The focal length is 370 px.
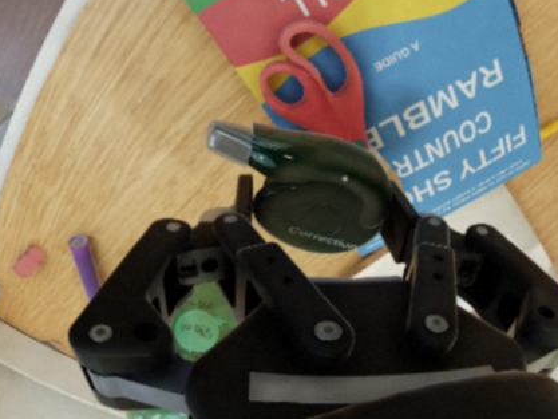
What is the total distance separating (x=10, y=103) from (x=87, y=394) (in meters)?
0.975

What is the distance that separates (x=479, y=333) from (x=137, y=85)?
21.9 cm

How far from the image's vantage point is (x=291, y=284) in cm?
8.6

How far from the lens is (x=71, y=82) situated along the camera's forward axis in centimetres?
20.3

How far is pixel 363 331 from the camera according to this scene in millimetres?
84

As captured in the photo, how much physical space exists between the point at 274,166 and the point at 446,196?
15.0 centimetres

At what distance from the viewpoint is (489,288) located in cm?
12.4

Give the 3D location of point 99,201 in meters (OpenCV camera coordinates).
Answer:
(-0.142, -0.004, 0.268)

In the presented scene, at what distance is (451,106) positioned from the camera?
19.1 centimetres

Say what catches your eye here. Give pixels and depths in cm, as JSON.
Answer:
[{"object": "purple marker", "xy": [84, 263], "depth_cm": 29.0}, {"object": "green correction tape", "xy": [305, 194], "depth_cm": 14.5}, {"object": "red scissors", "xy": [316, 113], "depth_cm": 18.3}]

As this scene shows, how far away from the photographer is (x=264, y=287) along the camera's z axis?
8.7cm

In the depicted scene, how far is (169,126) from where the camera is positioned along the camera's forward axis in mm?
229

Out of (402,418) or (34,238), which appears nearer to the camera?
(402,418)

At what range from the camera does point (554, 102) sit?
0.225 m

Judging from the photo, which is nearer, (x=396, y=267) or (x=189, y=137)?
(x=189, y=137)

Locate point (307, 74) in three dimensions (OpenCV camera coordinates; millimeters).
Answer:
(14, -65, 170)

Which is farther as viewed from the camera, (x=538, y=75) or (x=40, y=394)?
(x=40, y=394)

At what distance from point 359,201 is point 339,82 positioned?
6.9 cm
